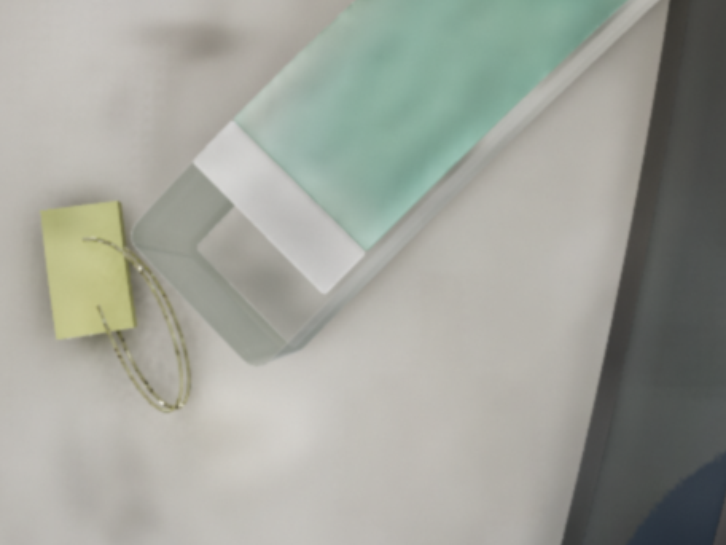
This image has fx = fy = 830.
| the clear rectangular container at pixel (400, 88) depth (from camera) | 16.6 cm |
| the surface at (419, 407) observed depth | 21.3 cm |
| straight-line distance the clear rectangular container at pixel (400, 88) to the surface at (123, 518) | 14.0 cm |
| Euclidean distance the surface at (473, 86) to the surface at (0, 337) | 15.0 cm |
